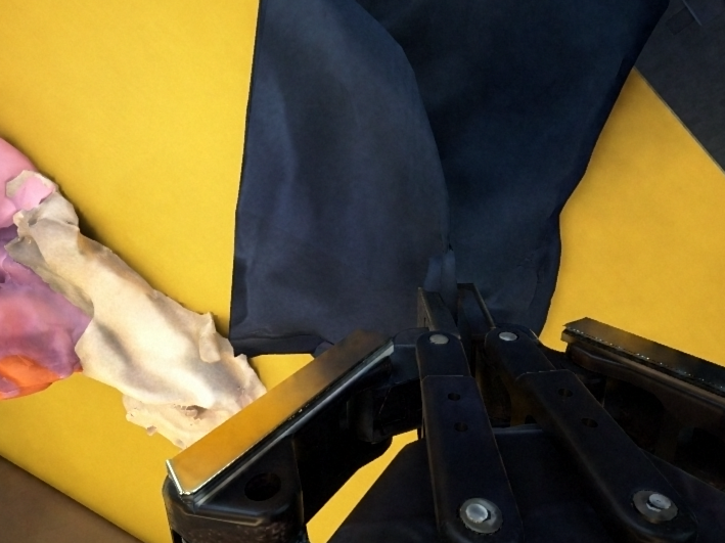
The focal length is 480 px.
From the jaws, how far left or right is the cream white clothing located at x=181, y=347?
165mm to the left
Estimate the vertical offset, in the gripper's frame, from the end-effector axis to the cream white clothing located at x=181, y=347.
120mm down
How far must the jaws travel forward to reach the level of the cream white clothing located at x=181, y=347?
184mm
